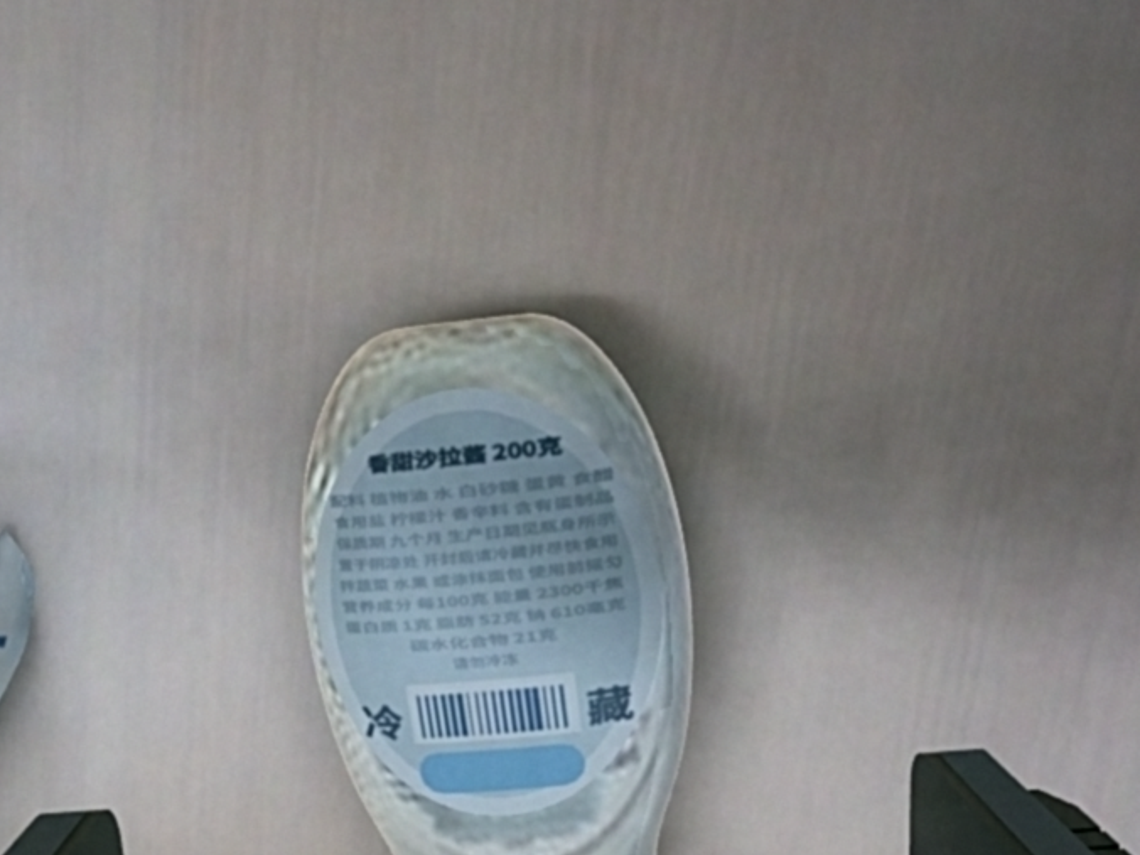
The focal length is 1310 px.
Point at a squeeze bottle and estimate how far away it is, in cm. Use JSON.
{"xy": [530, 614], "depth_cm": 22.6}
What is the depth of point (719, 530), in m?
0.27
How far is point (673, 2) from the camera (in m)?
0.24
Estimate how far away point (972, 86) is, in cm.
24.9
